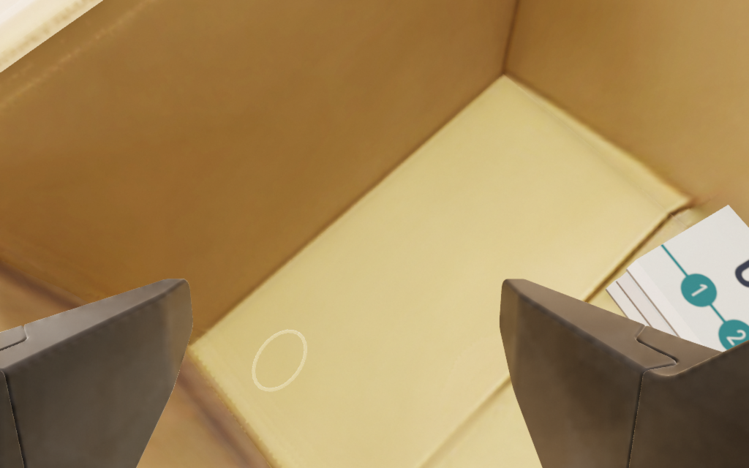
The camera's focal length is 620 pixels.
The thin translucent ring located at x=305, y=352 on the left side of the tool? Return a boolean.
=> true
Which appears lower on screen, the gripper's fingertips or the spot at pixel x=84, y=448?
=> the spot at pixel x=84, y=448
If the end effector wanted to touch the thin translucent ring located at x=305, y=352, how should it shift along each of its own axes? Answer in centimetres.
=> left: 3.8 centimetres / down: 14.0 centimetres / forward: 23.6 centimetres
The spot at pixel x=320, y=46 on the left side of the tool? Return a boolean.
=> true
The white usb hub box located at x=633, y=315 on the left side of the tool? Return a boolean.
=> false
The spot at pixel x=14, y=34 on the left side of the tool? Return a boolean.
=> true
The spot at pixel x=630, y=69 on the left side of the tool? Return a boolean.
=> false
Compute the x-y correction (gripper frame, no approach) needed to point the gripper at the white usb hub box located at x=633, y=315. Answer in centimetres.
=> right: 16.6 centimetres / down: 11.5 centimetres
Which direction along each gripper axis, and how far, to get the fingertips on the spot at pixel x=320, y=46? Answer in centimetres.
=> left: 1.9 centimetres / up: 4.5 centimetres / forward: 18.8 centimetres
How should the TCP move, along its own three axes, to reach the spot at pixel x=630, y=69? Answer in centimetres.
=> right: 15.7 centimetres / up: 3.0 centimetres / forward: 26.7 centimetres
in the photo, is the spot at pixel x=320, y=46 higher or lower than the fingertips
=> higher
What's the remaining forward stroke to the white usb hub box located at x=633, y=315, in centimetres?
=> 23.8 centimetres
